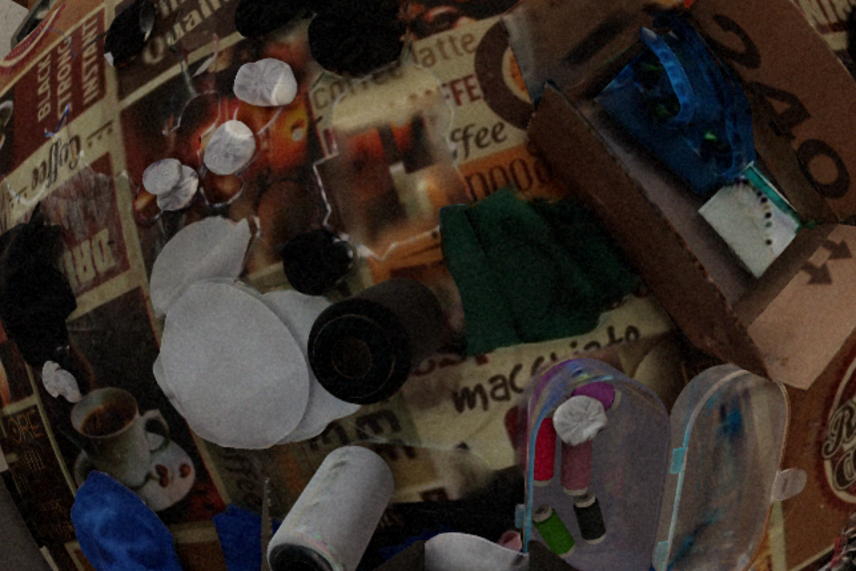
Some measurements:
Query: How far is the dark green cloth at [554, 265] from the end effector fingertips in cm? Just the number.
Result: 17.1
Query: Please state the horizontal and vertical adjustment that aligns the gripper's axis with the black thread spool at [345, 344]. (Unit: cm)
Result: left: 5.9; up: 4.7
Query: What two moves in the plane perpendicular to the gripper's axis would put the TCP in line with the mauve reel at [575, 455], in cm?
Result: right: 5.4; down: 2.8
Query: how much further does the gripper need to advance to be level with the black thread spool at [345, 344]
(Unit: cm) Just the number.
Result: 8.3
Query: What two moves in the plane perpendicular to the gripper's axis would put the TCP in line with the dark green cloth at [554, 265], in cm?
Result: right: 4.1; up: 8.0
